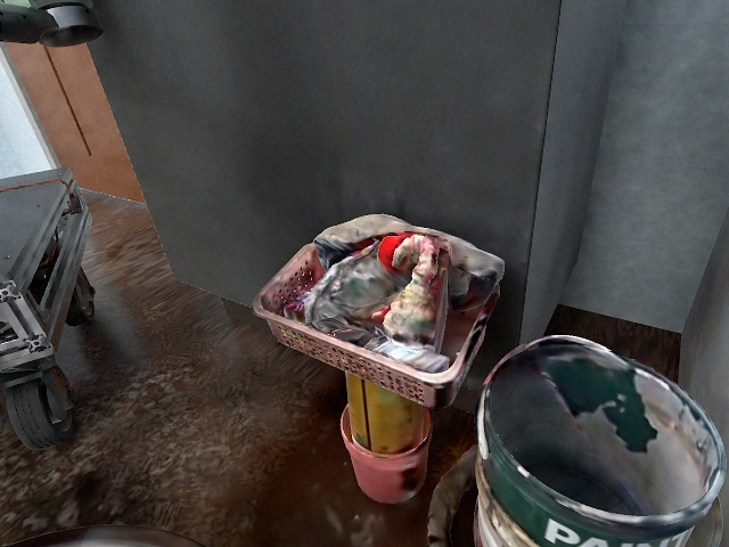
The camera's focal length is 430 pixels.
Depth check: is the spot at column 336, row 138 in front of the pink plastic basket near column 434, row 396 from the camera's point of view?
Options: No | Yes
No
Depth check: is the pink container near column 375, row 470 in front of the spot at column 591, row 299 from the camera's point of view?
Options: No | Yes
Yes
Depth check: is the spot at column 344, row 13 in front of the spot at column 625, row 176 from the camera's point of view?
Options: No | Yes
Yes
Depth check: is the spot at column 606, row 22 in front of the spot at column 672, row 295 from the camera's point of view?
Options: No | Yes
Yes
Distance from the pink container near column 375, row 470 to the spot at column 670, row 511?
Options: 223 mm | 688 mm | 473 mm | 324 mm
324 mm
